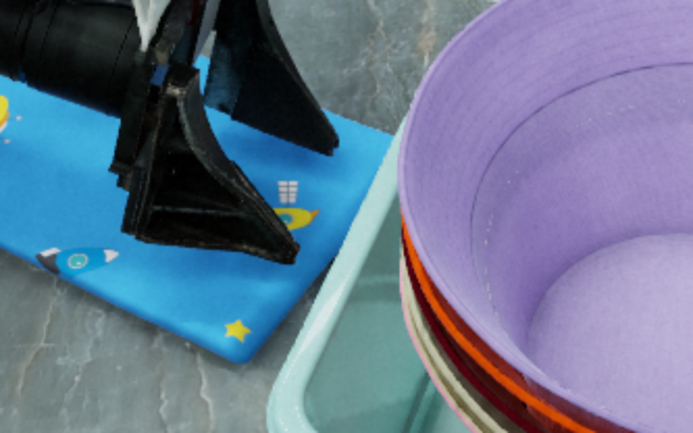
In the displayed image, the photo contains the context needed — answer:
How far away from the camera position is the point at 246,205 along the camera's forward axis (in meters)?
0.686

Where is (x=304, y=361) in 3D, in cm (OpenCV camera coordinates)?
(-1.6, 5.6, 53.8)

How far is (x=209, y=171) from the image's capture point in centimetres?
67.6

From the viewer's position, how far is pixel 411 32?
2.901ft

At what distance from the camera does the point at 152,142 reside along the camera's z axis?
0.669 m

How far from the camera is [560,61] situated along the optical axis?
21.55 inches

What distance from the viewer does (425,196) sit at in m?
0.485

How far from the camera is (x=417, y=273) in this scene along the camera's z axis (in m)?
0.466

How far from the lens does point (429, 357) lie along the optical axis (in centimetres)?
49.7

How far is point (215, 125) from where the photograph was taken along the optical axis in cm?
81.3

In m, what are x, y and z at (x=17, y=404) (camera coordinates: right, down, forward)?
(-0.170, 0.097, 0.711)

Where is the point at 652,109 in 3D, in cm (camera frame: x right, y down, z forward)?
(12.5, -4.4, 57.0)
